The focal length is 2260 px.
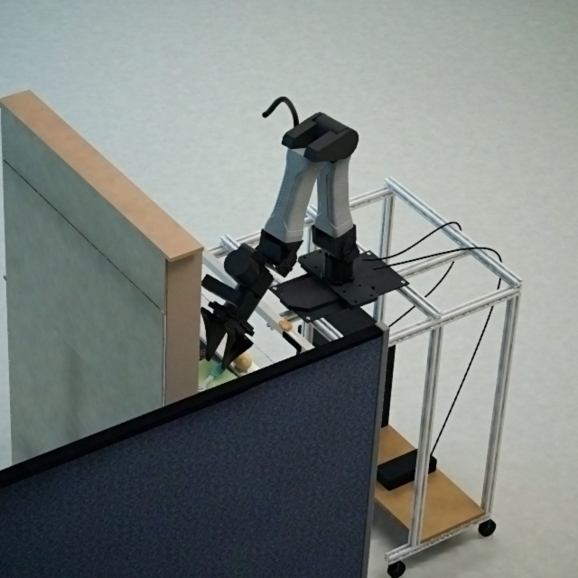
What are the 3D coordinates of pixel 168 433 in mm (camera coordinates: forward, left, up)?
(4144, 221, -265)

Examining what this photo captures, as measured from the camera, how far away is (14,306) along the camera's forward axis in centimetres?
475.4

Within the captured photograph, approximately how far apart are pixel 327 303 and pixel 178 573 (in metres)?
0.651

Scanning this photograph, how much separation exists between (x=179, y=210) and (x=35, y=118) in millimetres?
1757

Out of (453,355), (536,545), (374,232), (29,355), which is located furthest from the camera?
(374,232)

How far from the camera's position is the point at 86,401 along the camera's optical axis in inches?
181.01

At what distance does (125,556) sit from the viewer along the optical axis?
167.43 inches

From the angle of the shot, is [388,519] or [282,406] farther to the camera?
[388,519]

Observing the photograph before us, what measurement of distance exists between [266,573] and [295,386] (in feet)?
1.518

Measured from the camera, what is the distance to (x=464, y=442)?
5.449 meters

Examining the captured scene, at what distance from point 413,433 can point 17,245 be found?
127.0 cm

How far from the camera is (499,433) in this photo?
16.393 ft

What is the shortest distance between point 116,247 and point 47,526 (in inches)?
21.69

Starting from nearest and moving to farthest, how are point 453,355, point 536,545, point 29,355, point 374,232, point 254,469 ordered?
point 254,469
point 29,355
point 536,545
point 453,355
point 374,232

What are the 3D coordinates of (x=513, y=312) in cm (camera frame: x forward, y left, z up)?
(479.4, -47.5, -5.1)

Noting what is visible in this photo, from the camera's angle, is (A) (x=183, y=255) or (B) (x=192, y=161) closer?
(A) (x=183, y=255)

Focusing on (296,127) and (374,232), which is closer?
(296,127)

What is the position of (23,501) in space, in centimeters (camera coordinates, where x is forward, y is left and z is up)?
(401.2, 47.0, -37.7)

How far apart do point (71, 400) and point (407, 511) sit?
0.887 metres

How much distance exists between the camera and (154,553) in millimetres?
4298

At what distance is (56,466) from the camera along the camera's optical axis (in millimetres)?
4011

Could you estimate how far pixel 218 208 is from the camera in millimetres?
6214

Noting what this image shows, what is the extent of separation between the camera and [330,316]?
206.68 inches
